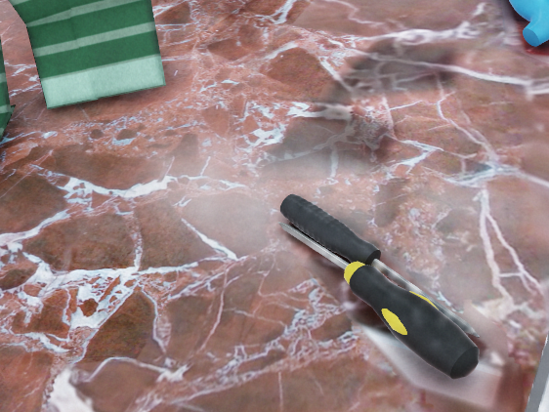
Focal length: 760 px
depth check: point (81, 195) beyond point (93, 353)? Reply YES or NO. YES
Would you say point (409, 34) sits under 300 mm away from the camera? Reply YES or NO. NO
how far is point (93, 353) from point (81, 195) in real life ~146 mm
